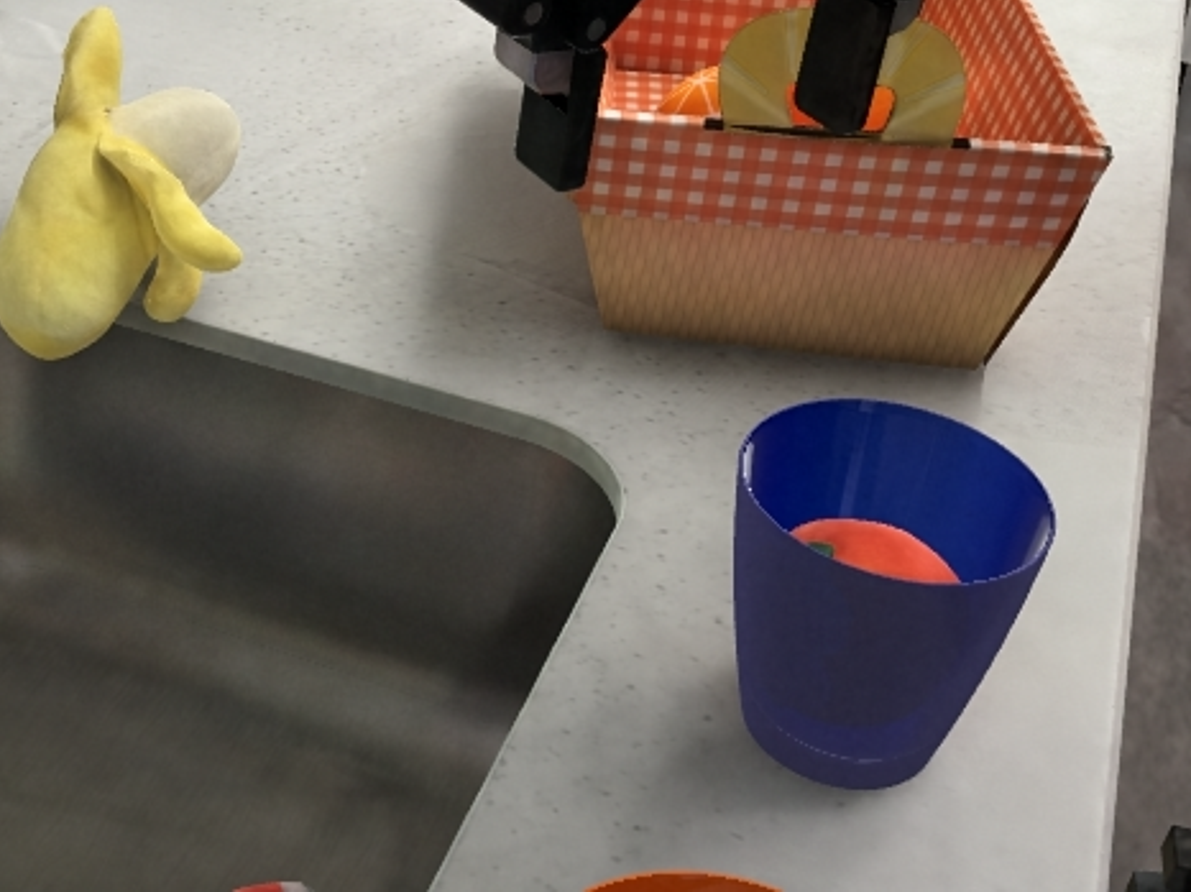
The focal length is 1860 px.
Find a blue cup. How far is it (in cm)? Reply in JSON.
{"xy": [831, 678], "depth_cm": 44.9}
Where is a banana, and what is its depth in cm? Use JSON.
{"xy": [106, 172], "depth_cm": 64.2}
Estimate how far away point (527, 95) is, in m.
0.443
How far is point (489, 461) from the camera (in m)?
0.640
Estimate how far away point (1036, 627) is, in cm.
53.8
